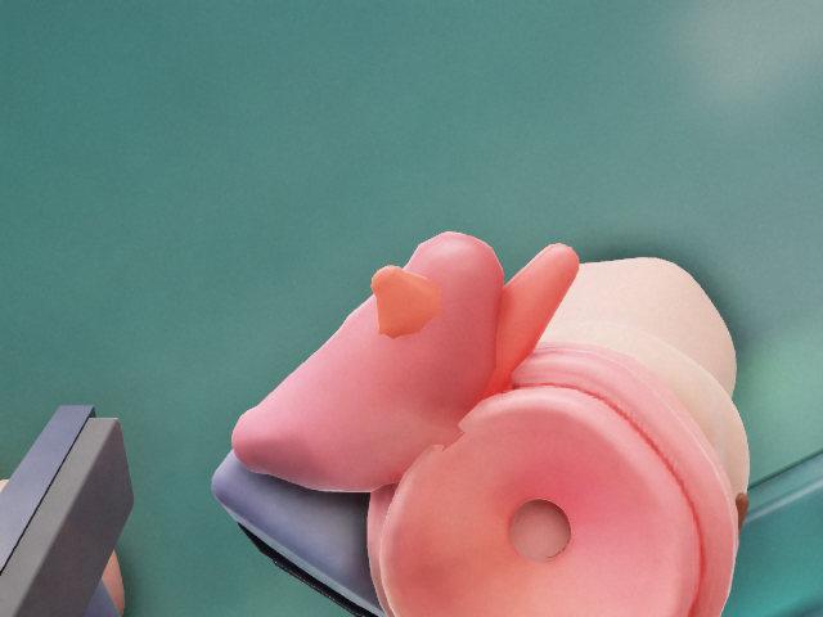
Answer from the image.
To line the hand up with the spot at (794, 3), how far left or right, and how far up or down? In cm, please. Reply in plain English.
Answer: It needs 4.7 cm to the right and 3.1 cm up.
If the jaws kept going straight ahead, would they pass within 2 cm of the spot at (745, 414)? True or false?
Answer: false
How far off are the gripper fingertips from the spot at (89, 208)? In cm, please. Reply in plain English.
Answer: I'd put it at 9.9 cm.
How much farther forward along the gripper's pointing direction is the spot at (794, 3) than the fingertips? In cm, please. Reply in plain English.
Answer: I'd say 7.6 cm.
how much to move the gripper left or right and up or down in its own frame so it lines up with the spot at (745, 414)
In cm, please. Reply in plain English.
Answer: The alignment correction needed for the spot at (745, 414) in the gripper's own frame is 3.9 cm to the right and 2.5 cm down.
